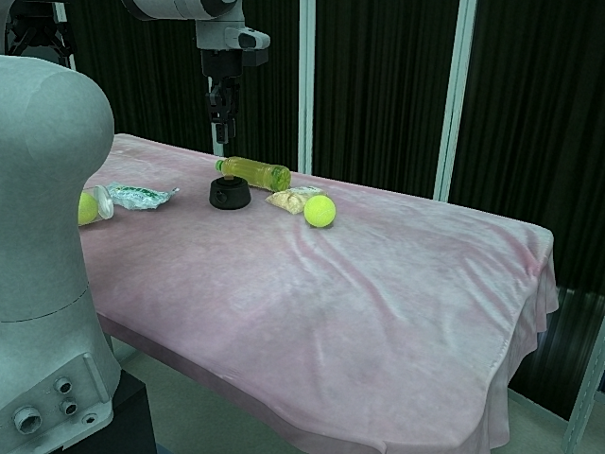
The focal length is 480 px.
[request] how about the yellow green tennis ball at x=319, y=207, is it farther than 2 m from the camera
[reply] Nope
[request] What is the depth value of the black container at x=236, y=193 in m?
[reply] Roughly 1.086 m
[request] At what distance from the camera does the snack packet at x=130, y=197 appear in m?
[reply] Roughly 1.096 m
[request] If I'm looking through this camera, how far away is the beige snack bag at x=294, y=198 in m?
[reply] Roughly 1.102 m
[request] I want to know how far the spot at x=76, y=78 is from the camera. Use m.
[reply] Roughly 0.398 m
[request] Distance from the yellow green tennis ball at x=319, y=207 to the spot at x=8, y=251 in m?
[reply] Roughly 0.623 m
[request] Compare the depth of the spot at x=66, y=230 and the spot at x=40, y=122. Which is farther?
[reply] The spot at x=66, y=230
